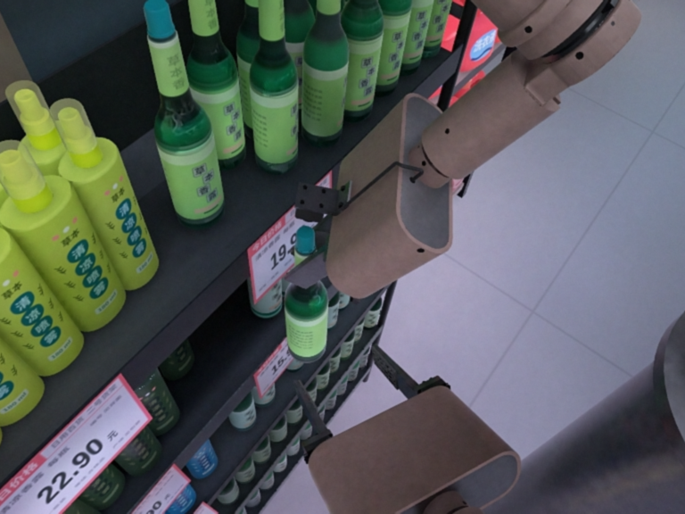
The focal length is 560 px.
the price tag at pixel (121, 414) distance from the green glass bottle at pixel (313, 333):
0.21 m
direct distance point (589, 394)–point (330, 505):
1.69 m
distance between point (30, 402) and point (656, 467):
0.49 m
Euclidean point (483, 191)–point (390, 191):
2.04 m
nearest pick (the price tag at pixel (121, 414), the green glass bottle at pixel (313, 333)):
the price tag
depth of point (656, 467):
0.39 m
